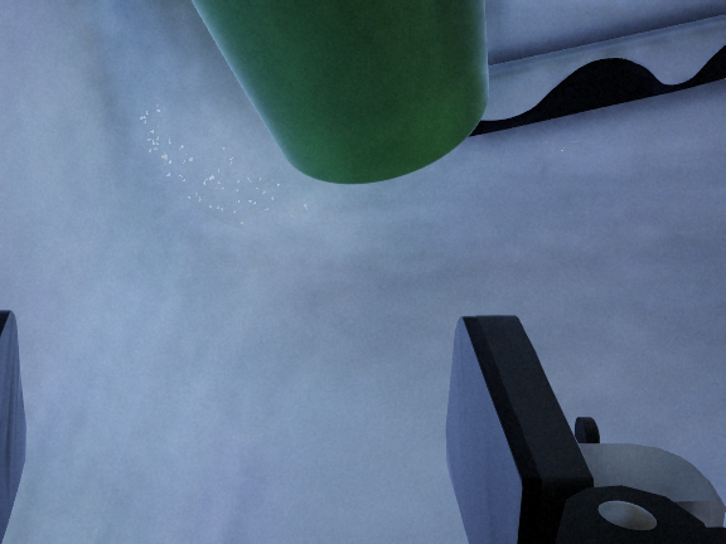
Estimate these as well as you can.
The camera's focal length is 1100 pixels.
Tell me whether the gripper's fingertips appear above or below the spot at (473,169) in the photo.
below
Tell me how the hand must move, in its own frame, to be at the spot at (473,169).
right by 0.071 metres / down by 0.045 metres / forward by 0.192 metres
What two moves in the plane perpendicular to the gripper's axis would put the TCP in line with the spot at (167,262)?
left by 0.021 metres / down by 0.064 metres
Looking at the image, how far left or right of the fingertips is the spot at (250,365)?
right by 0.003 metres
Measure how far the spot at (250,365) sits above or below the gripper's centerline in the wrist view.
down by 0.086 metres
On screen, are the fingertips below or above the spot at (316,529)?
above
